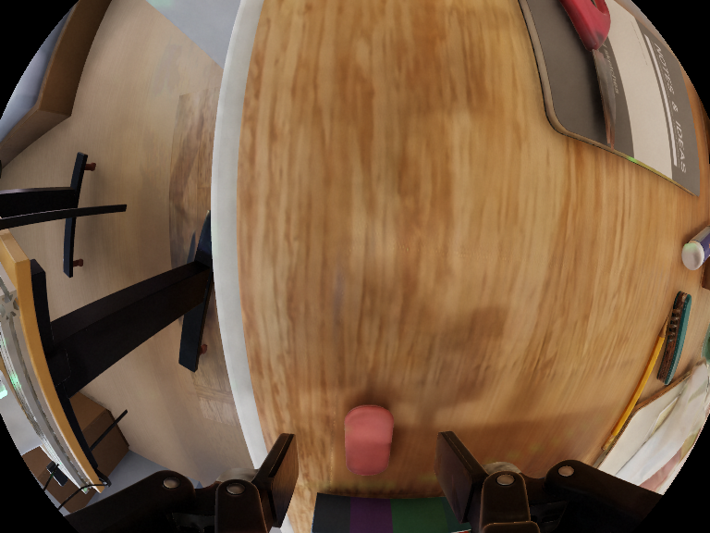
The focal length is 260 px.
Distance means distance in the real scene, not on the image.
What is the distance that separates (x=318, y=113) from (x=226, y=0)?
0.18 m

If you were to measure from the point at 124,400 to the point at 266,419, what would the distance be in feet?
6.05

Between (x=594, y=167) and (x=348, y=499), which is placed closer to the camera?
(x=594, y=167)

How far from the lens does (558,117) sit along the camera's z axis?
7.3 cm

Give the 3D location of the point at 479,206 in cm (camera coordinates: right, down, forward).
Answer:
(4.6, -2.2, 8.9)

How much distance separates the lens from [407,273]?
0.10 m

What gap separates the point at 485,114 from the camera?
0.266 ft

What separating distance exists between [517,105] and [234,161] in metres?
0.12

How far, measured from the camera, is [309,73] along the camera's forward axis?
0.08 meters

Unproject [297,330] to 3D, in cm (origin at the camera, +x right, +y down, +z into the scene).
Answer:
(-2.3, 2.5, 10.1)

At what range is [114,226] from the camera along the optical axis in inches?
32.41

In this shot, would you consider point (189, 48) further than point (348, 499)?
Yes

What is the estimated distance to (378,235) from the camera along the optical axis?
3.63 inches

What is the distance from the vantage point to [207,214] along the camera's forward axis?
2.327ft

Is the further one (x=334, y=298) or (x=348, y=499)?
(x=348, y=499)

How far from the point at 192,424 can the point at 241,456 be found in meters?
0.32

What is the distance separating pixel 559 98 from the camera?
0.231ft
